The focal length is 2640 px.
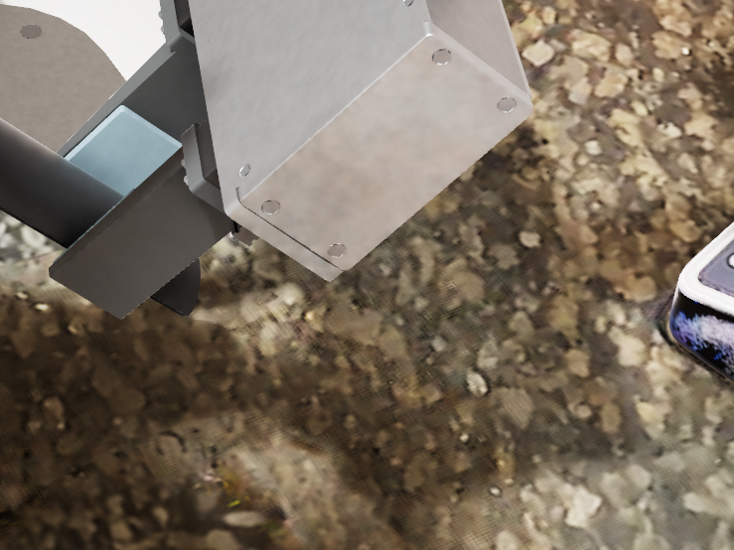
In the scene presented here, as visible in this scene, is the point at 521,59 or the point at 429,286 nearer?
the point at 429,286

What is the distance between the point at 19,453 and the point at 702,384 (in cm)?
23.8

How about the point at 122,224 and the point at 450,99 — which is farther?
the point at 122,224

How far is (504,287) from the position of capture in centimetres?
94.6

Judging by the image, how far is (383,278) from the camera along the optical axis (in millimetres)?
944

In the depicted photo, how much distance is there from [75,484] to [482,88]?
224 mm

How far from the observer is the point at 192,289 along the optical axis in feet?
2.787

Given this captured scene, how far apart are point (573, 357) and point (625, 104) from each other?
13.3 centimetres

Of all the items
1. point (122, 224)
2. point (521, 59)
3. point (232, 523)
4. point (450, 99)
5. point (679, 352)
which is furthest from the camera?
point (521, 59)

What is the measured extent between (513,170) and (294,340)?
0.395 ft

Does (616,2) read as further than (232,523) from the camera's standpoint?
Yes

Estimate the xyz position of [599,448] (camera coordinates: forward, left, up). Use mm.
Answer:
(899, -79, -59)

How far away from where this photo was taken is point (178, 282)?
2.776ft

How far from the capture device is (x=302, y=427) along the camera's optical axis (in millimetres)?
895

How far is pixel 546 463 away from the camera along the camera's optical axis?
2.929ft

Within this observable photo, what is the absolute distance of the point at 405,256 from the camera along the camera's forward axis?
37.48 inches

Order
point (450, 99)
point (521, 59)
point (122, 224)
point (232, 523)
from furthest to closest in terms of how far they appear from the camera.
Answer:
point (521, 59) > point (232, 523) > point (122, 224) > point (450, 99)

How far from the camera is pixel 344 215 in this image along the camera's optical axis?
756 mm

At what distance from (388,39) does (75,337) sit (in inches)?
9.03

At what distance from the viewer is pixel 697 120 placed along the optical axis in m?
1.012

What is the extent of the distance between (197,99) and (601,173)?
20.4 cm

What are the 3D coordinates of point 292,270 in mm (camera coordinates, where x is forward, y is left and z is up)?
(943, 27, 2)

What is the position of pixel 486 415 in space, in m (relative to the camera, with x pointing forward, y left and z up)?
(0.905, -0.041, -0.048)
